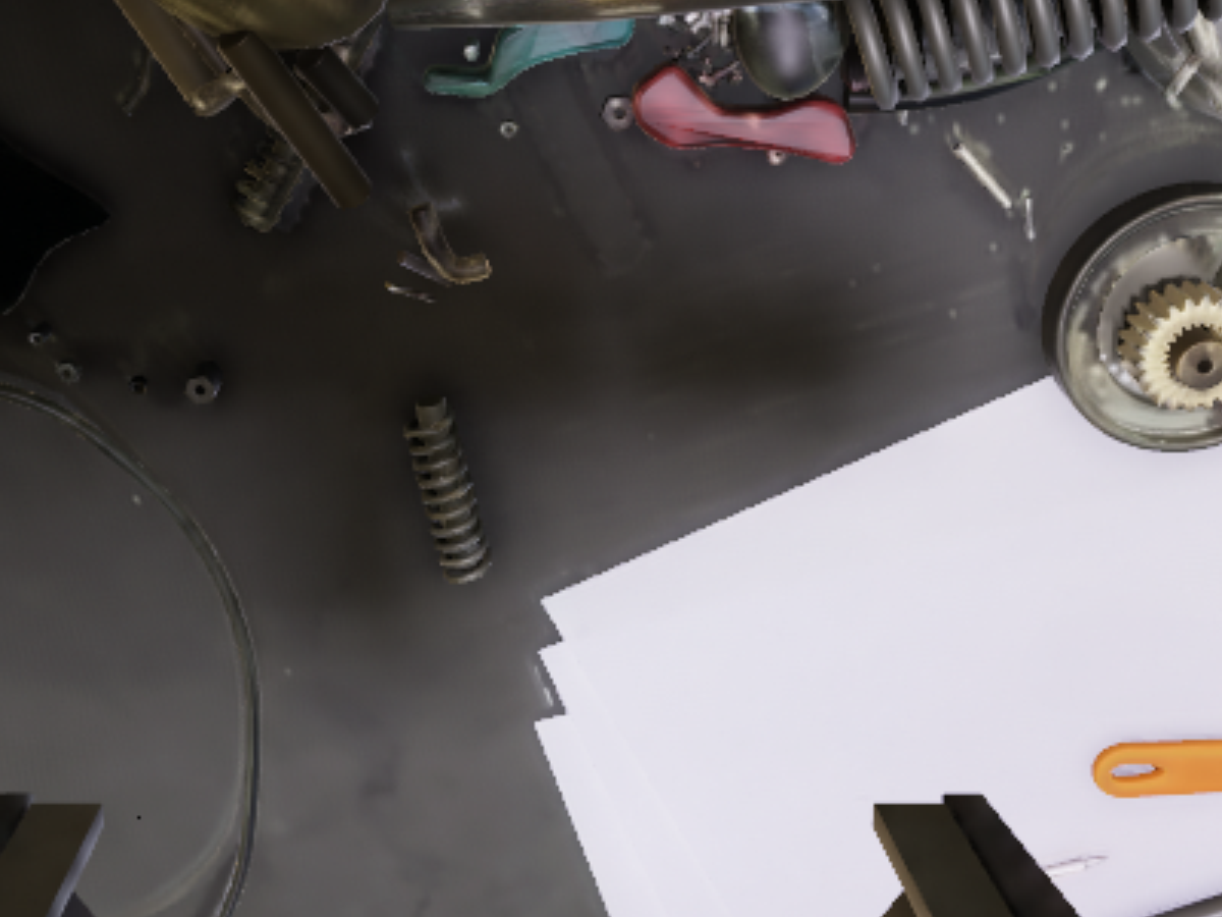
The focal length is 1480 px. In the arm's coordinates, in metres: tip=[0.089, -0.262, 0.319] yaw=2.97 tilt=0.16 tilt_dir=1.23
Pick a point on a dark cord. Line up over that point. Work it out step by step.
Dark cord: pixel (111, 450)
Where the gripper would land: (508, 246)
Error right in the picture ≈ -0.105 m
Error up in the picture ≈ -0.054 m
Picture right, in the arm's axes = (cos(yaw), sin(yaw)) = (cos(2.97), sin(2.97)) = (-0.985, 0.171)
Picture up, in the arm's axes = (-sin(yaw), cos(yaw)) = (-0.171, -0.985)
Move = error right × picture right + error up × picture up = -0.105 × (-0.985, 0.171) + (-0.054) × (-0.171, -0.985) = (0.113, 0.035) m
Target = tip + move = (0.089, -0.262) + (0.113, 0.035) = (0.202, -0.227) m
Length of the move = √(0.113² + 0.035²) = 0.118 m
Lined up before moving (within 0.02 m)? 0.118 ≥ 0.02, so no
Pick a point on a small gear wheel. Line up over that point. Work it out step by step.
Small gear wheel: pixel (1171, 365)
Where the gripper would land: (508, 246)
Error right in the picture ≈ 0.161 m
Error up in the picture ≈ -0.022 m
Picture right, in the arm's axes = (cos(yaw), sin(yaw)) = (cos(2.97), sin(2.97)) = (-0.985, 0.171)
Picture up, in the arm's axes = (-sin(yaw), cos(yaw)) = (-0.171, -0.985)
Move = error right × picture right + error up × picture up = 0.161 × (-0.985, 0.171) + (-0.022) × (-0.171, -0.985) = (-0.155, 0.049) m
Target = tip + move = (0.089, -0.262) + (-0.155, 0.049) = (-0.066, -0.213) m
Length of the move = √((-0.155)² + 0.049²) = 0.163 m
Lined up before moving (within 0.02 m)? 0.163 ≥ 0.02, so no
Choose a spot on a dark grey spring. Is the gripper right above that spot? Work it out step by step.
Dark grey spring: pixel (444, 460)
Where the gripper would land: (508, 246)
Error right in the picture ≈ -0.016 m
Error up in the picture ≈ -0.053 m
Picture right, in the arm's axes = (cos(yaw), sin(yaw)) = (cos(2.97), sin(2.97)) = (-0.985, 0.171)
Picture up, in the arm's axes = (-sin(yaw), cos(yaw)) = (-0.171, -0.985)
Move = error right × picture right + error up × picture up = -0.016 × (-0.985, 0.171) + (-0.053) × (-0.171, -0.985) = (0.025, 0.049) m
Target = tip + move = (0.089, -0.262) + (0.025, 0.049) = (0.114, -0.213) m
Length of the move = √(0.025² + 0.049²) = 0.055 m
Lined up (within 0.02 m)? 0.055 ≥ 0.02, so no
